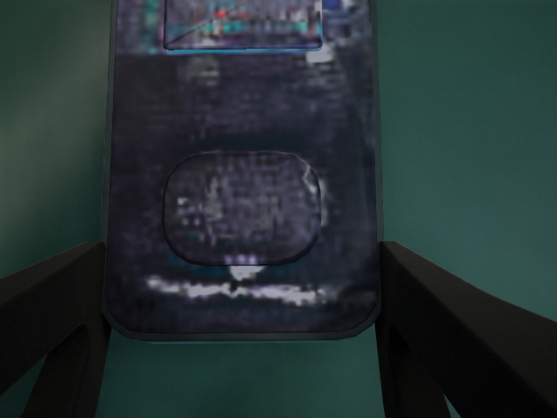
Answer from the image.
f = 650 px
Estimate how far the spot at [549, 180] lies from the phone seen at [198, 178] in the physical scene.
Around 4.0 inches.
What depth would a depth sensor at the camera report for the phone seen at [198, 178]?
Around 4.2 inches.
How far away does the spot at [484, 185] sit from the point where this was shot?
Around 6.5 inches.
